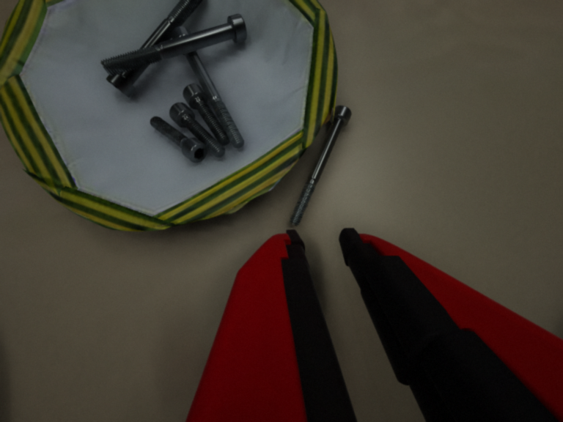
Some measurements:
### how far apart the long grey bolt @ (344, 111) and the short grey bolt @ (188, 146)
It's about 0.077 meters.

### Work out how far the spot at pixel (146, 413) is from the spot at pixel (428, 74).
Just about 0.232 meters.

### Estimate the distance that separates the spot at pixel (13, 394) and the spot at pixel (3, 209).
0.092 meters

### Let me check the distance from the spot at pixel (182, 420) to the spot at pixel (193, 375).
I get 0.020 meters.

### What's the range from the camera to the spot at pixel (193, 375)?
It's 0.091 meters away.

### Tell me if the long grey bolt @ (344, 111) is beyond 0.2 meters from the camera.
no

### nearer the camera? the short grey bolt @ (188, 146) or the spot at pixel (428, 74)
The short grey bolt @ (188, 146) is closer.

